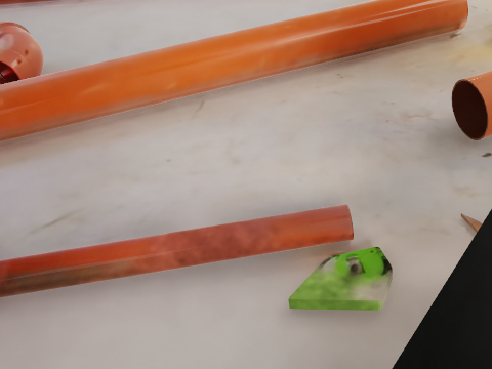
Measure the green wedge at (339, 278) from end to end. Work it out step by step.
Real span ≈ 11.4 cm
Endpoints: (306, 278), (392, 278)
Span in the image = 392 - 306 = 86 px
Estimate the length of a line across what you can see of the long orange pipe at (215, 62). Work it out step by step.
Real span ≈ 10.6 cm
Endpoints: (209, 36), (221, 87)
Span in the image = √((221 - 209)² + (87 - 36)²) = 52 px
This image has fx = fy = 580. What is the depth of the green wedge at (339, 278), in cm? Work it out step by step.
Depth = focal length × real span / span in the image = 580 × 11.4 / 86 = 76.9 cm
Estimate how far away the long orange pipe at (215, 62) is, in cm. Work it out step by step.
Depth = focal length × real span / span in the image = 580 × 10.6 / 52 = 118.2 cm
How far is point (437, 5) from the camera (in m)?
1.272
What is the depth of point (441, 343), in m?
0.284
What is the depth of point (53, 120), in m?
1.141
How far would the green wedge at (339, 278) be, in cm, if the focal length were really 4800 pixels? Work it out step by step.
Depth = focal length × real span / span in the image = 4800 × 11.4 / 86 = 636.3 cm
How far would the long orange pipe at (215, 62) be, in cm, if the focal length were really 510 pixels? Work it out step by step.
Depth = focal length × real span / span in the image = 510 × 10.6 / 52 = 104.0 cm
